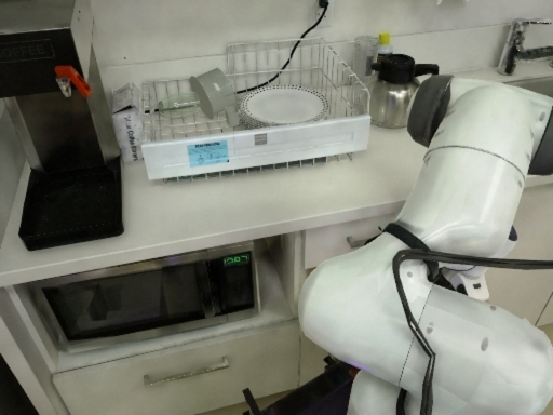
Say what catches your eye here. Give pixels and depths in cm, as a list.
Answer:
- grey container [230, 121]: 139.1 cm
- white wire dish rack [258, 143]: 115.1 cm
- plate [298, 104]: 144.3 cm

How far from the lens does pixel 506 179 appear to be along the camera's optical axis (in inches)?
19.29

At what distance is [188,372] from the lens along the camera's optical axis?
4.403ft

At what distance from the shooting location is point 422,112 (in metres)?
0.63

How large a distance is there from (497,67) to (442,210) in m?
1.49

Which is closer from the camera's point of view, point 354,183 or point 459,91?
point 459,91

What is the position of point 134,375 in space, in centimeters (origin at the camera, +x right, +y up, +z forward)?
(-39.3, -46.5, 132.4)

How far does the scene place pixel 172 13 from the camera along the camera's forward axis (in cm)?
135.2

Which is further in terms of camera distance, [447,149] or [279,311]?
[279,311]

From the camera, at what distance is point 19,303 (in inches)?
42.92

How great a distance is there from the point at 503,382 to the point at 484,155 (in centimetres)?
22.1

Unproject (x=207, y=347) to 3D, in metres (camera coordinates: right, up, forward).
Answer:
(-0.191, -0.391, 1.335)

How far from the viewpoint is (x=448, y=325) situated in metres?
0.44

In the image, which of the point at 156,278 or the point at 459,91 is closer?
the point at 459,91

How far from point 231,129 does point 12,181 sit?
1.935 ft

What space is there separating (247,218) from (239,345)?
0.46 metres

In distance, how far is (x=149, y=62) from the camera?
1.42 m

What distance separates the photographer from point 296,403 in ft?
2.74
